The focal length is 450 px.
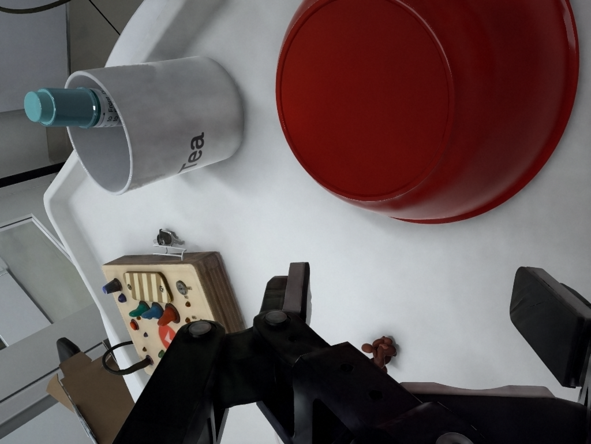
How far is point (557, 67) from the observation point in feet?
0.637

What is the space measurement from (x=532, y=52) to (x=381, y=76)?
6.1 centimetres

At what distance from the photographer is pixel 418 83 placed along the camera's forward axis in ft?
0.620

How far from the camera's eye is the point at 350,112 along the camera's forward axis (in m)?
0.215

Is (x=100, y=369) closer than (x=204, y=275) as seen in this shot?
No

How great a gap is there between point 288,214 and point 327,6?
0.172m

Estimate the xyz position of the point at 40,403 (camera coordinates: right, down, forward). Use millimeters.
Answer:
(-780, 554, 1377)

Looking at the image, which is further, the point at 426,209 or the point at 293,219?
the point at 293,219

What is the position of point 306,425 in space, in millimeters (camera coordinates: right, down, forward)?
(2, 43, 96)

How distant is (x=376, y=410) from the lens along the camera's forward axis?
0.254 feet

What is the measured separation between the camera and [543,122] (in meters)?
0.202

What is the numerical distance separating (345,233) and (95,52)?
1792 millimetres

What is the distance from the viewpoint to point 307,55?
218 mm

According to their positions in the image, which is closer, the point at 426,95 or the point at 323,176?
the point at 426,95

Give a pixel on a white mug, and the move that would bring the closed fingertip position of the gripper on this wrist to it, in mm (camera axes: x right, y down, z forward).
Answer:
[167,128], offset (-123, -81, 122)

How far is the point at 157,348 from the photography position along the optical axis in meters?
0.516

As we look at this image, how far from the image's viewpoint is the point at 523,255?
0.800 ft

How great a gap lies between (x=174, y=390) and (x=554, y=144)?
203mm
